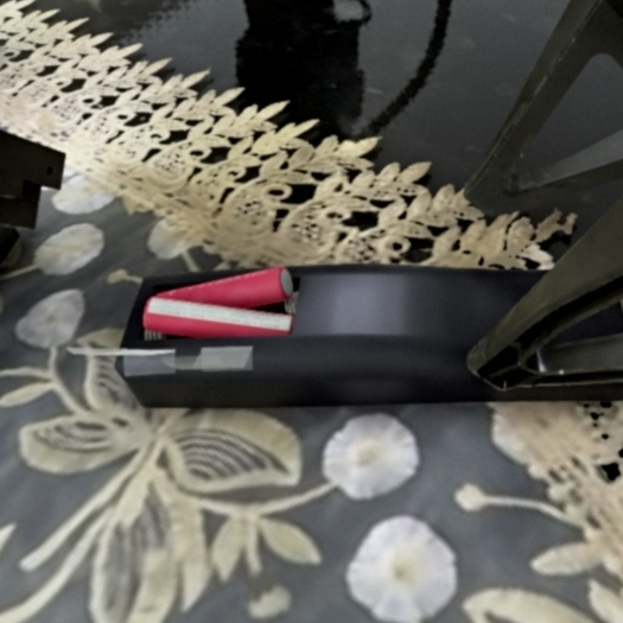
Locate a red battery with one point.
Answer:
(188, 318)

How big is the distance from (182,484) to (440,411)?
77 mm

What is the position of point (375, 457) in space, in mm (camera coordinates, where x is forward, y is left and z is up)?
(207, -18, -41)

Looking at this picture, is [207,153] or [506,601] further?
[207,153]

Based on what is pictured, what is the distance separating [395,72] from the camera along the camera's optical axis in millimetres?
332

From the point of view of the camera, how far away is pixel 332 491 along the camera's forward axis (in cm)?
20.3

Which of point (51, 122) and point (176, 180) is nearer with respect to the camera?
point (176, 180)

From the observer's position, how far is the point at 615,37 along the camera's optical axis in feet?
0.579

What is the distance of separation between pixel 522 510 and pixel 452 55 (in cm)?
22.5

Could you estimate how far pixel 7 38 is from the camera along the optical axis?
0.413m

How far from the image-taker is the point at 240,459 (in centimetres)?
21.5

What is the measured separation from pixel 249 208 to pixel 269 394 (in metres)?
0.095

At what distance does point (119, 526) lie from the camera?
0.209 meters

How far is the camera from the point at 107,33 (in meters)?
0.397

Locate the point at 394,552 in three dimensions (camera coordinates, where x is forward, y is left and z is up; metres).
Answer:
(0.189, -0.022, -0.062)

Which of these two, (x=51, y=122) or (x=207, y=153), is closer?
(x=207, y=153)

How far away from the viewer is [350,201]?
0.906ft

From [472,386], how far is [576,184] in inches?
2.68
